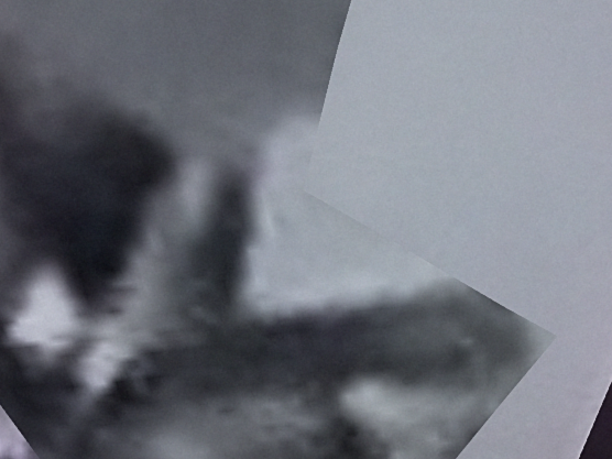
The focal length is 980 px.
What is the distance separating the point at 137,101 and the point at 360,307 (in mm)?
46

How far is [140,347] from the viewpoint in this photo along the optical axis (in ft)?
0.478

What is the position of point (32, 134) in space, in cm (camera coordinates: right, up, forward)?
(-3.6, 1.2, 12.9)

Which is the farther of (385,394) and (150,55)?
(385,394)

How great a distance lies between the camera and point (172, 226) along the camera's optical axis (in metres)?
0.138

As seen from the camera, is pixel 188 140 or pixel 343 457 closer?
pixel 188 140

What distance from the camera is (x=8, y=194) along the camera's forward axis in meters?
0.132

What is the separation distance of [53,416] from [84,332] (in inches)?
0.66

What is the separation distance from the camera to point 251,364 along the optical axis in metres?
0.151

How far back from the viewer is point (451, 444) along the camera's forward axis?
16.6 centimetres

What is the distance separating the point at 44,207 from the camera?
0.437 ft

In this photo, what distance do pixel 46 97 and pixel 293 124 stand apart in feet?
0.107

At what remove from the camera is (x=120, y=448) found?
156 mm

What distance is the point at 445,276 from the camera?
0.148m

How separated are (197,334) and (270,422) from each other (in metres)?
0.022

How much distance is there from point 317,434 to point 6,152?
2.68 inches

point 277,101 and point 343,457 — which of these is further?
point 343,457

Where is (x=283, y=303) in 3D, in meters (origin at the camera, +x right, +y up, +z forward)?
(-0.003, -0.011, 0.147)

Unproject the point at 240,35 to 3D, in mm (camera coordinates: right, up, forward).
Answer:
(-8, 25, 126)

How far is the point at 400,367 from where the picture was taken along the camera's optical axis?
0.156 metres
